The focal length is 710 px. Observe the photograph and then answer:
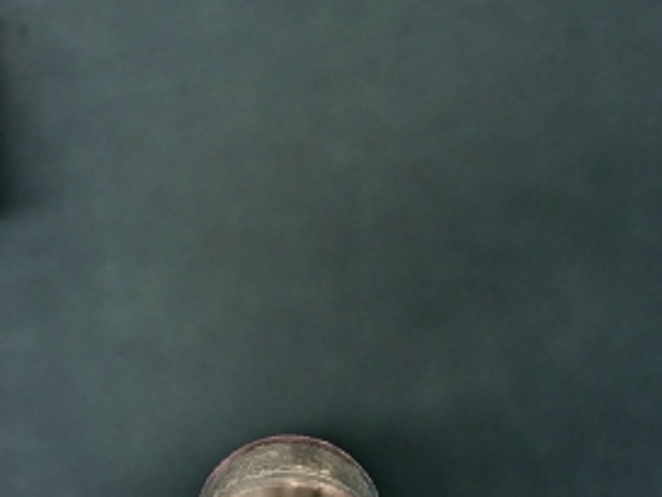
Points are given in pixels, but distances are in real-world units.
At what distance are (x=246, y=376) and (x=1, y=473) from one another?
80mm

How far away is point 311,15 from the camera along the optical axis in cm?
19.9

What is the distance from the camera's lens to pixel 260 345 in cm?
20.9

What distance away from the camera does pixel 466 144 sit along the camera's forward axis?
205 millimetres

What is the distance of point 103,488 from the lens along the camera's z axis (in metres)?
0.211

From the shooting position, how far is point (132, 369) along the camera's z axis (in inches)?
8.18

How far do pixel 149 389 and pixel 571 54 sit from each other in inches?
6.15

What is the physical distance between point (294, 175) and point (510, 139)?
0.063 metres

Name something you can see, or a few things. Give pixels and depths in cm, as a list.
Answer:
- round container (272,459): 19.4 cm

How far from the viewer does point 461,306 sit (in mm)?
210

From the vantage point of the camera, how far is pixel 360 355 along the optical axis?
0.690 feet

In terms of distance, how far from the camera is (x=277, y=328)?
0.208 meters

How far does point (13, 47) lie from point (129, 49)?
3.2cm

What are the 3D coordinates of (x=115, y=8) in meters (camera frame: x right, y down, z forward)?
(-0.060, -0.066, 0.197)

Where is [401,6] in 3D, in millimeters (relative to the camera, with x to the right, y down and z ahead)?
(20, -68, 200)
